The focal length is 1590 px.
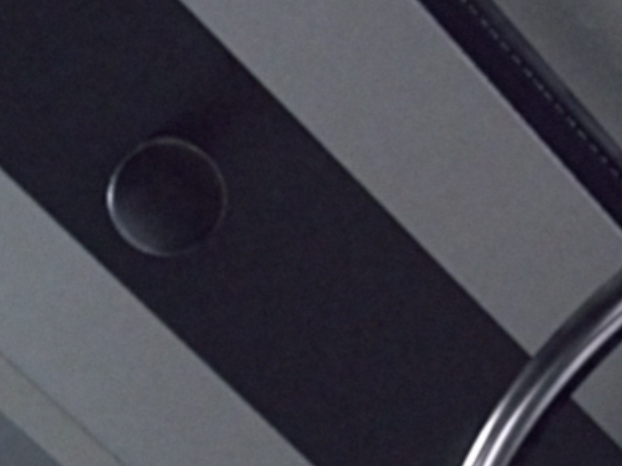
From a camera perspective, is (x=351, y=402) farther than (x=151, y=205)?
Yes

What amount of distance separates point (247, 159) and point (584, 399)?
1.481 metres

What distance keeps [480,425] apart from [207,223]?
57mm

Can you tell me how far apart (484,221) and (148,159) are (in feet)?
4.737

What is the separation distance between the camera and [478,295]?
1.576m

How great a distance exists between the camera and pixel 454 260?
156.5 centimetres

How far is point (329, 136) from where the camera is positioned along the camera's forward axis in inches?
60.13

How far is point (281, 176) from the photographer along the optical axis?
0.169 meters

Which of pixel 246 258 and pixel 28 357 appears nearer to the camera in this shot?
pixel 246 258

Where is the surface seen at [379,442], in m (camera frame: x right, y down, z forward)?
(0.007, 0.023, 0.173)

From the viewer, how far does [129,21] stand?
16.6cm

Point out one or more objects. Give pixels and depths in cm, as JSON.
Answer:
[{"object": "black stand", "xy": [374, 356], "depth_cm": 17.2}]

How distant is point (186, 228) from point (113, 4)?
0.147ft

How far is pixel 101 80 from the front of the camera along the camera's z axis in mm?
166

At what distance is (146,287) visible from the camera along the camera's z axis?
169 millimetres

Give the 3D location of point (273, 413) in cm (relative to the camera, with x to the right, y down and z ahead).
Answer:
(-0.4, 1.9, 17.2)

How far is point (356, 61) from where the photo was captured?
4.967 ft

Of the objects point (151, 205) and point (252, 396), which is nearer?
point (151, 205)
